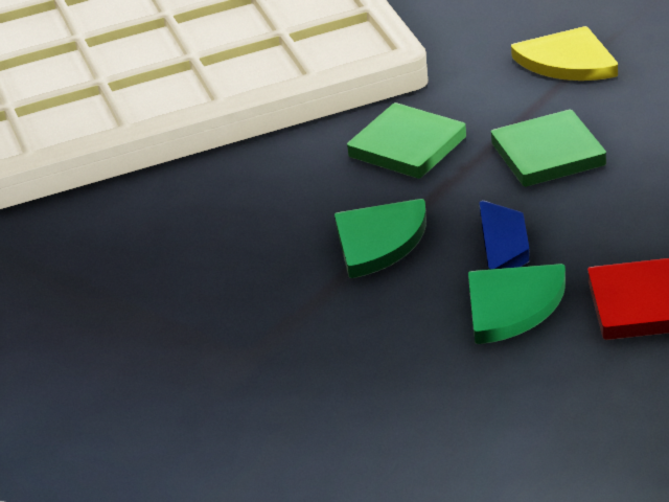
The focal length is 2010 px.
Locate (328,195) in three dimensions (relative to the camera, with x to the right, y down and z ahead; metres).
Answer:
(-0.002, -0.015, 0.553)

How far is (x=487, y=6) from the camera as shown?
0.627 metres

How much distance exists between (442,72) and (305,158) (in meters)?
0.057

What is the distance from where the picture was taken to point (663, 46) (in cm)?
59.8

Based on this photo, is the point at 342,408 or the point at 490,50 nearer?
the point at 342,408

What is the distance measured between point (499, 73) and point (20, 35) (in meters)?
0.151

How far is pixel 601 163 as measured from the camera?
0.549 metres

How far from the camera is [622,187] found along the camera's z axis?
54.2 cm

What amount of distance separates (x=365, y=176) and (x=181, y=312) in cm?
7.3

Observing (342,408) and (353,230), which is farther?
(353,230)

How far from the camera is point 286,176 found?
0.563 meters

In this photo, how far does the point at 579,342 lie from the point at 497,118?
104 mm

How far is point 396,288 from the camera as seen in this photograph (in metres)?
0.516

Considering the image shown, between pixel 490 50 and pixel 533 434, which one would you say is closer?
pixel 533 434

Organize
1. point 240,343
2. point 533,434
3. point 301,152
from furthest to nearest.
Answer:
point 301,152
point 240,343
point 533,434

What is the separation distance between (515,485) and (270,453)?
2.31 inches

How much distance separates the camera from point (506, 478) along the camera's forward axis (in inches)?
17.92

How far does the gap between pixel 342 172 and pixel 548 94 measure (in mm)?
68

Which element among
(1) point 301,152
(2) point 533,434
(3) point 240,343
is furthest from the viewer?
(1) point 301,152

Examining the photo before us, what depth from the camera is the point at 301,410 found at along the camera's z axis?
1.579ft

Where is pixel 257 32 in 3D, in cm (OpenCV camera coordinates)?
(-2.3, -6.7, 61.4)

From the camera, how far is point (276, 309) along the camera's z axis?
51.4 cm

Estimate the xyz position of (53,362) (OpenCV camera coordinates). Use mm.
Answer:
(-71, 28, 506)
